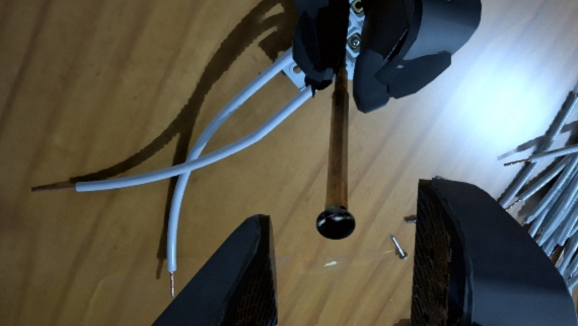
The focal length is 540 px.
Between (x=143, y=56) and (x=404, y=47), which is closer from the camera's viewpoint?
(x=404, y=47)

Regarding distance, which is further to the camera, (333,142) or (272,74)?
(272,74)

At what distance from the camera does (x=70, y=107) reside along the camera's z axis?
255 mm

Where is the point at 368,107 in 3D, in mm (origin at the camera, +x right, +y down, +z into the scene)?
(24, -16, 157)

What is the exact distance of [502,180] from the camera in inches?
12.41

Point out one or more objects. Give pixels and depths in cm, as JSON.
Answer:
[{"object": "screwdriver", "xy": [339, 216], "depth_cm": 12.9}, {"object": "white wire", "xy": [278, 66], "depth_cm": 23.5}]

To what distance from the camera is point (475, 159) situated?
0.305 m

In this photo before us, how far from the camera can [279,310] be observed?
0.335 meters

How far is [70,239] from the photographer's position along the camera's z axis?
0.947 ft

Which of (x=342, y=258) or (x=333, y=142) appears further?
(x=342, y=258)

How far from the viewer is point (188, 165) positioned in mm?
259

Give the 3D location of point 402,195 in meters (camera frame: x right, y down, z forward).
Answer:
(0.065, 0.019, 0.309)

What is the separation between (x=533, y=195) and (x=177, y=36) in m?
0.230

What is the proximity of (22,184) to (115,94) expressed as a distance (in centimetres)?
6.1

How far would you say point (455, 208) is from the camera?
90 millimetres

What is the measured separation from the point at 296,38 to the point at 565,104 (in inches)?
8.10

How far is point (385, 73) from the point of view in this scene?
5.84 inches

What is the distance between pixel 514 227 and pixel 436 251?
15mm
